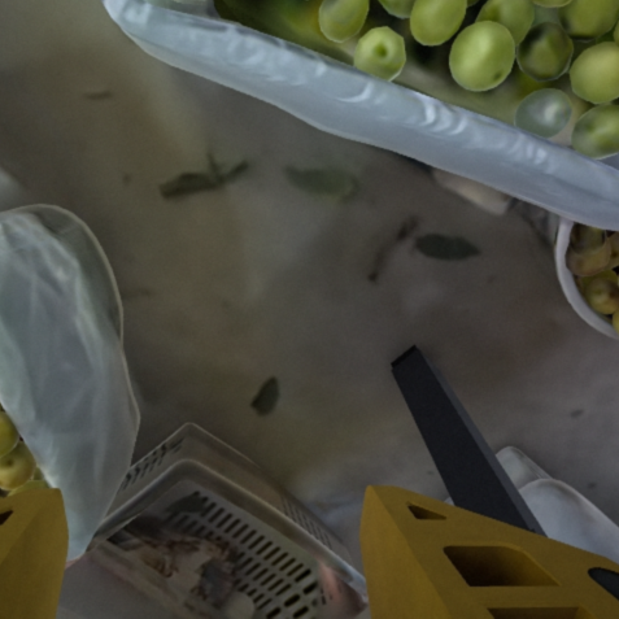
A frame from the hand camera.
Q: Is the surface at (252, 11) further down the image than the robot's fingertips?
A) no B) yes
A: A
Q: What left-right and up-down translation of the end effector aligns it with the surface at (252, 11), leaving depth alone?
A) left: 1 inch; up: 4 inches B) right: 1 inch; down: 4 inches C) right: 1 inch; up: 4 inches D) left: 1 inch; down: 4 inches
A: C
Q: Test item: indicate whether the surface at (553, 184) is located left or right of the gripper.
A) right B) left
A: A
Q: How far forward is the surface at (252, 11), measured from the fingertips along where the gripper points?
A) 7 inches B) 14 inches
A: B
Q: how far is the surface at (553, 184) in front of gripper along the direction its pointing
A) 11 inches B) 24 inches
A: A
